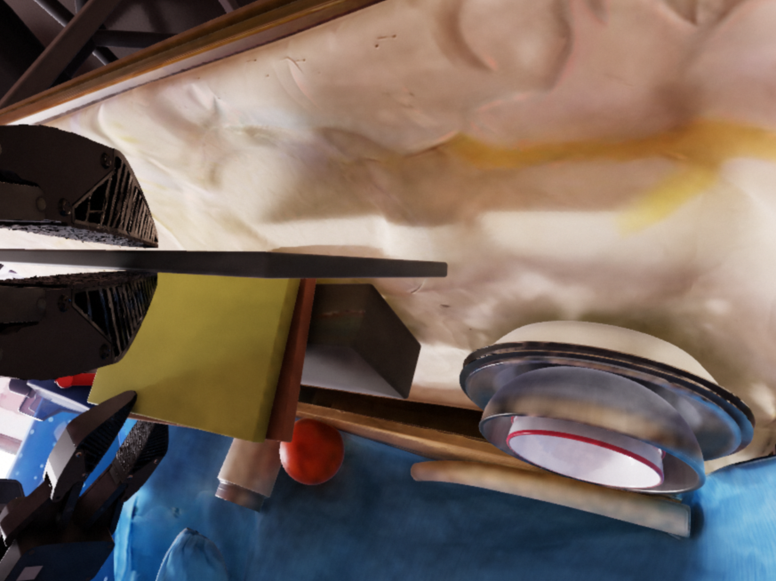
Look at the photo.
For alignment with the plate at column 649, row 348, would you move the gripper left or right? right
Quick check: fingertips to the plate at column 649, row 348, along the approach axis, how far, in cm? approximately 8.9cm
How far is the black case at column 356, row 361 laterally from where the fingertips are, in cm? right 7.7cm
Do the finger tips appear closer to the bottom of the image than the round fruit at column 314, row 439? nope
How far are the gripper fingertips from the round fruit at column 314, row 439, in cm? approximately 35.6cm
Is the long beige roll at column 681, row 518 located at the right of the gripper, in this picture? yep
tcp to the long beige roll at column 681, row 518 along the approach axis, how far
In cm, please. approximately 16.2cm
